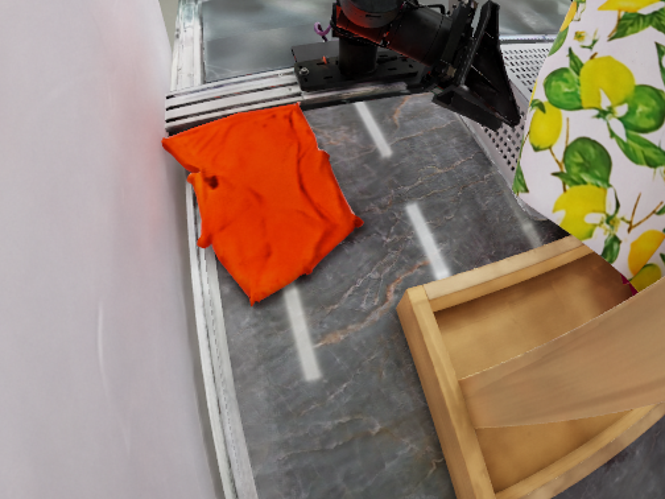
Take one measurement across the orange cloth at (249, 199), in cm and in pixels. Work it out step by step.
Real size ≈ 17.8 cm
Edges: (200, 225), (329, 159)
Apparent size = √((329 - 200)² + (225 - 159)²) = 145 px
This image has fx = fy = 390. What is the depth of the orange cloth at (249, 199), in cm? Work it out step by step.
Depth = focal length · real size / apparent size = 390 · 17.8 / 145 = 47.9 cm
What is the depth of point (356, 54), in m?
0.553
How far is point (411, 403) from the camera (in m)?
0.327
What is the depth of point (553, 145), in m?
0.134
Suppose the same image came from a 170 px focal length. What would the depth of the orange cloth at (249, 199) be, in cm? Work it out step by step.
Depth = focal length · real size / apparent size = 170 · 17.8 / 145 = 20.9 cm
